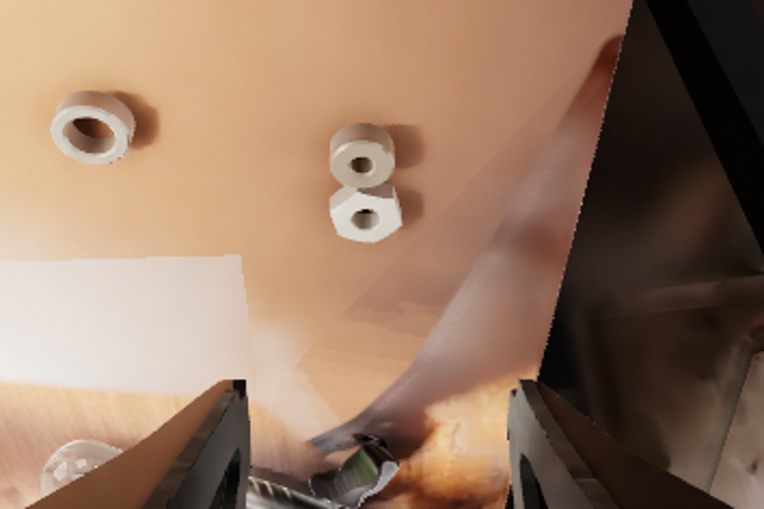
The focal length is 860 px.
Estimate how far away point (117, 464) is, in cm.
10.6
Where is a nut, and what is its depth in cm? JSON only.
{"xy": [344, 225], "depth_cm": 24.1}
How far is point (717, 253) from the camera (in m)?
1.412
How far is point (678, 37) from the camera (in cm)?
75.9
